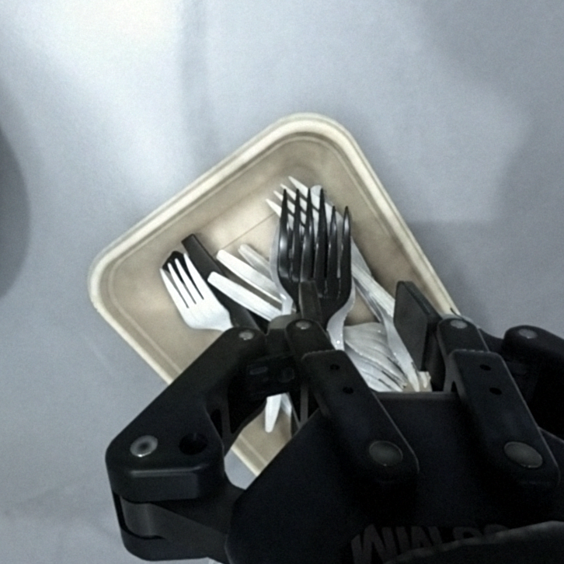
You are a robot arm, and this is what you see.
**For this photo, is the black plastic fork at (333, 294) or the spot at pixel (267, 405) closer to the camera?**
The closer one is the black plastic fork at (333, 294).

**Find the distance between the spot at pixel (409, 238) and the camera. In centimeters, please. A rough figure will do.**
About 19 centimeters.

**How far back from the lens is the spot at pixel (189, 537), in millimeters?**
The depth is 78 millimeters.

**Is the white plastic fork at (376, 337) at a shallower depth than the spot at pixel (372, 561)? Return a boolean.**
False

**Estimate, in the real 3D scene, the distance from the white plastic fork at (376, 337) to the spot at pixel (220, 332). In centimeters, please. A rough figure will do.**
Roughly 10 centimeters.

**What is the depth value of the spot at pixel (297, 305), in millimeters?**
I'd say 229 millimeters.

